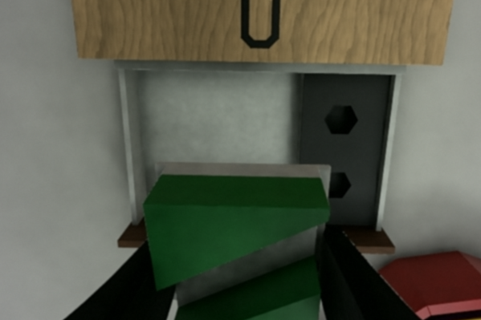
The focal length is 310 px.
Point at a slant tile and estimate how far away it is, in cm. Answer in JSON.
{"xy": [201, 243], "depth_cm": 8.0}
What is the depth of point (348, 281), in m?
0.079
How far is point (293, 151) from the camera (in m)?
0.175
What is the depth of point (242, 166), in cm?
9.4
